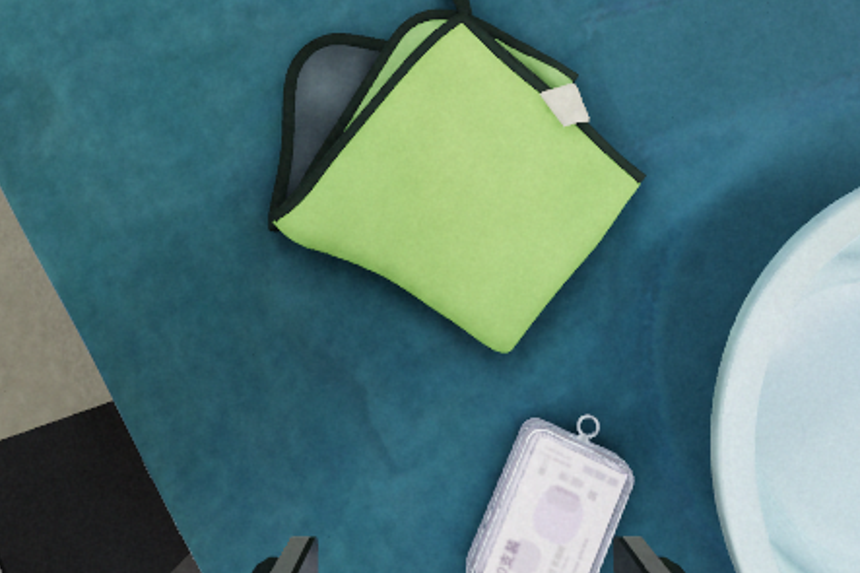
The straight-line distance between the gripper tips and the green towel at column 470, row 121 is 225 mm.
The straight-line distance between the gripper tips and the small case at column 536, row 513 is 155 mm.
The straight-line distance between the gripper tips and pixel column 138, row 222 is 278 mm.
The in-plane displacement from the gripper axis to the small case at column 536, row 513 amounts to 43 mm to the right and 38 mm down.
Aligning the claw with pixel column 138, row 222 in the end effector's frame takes 184 mm to the left and 114 mm up.
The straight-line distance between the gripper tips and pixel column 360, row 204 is 197 mm.
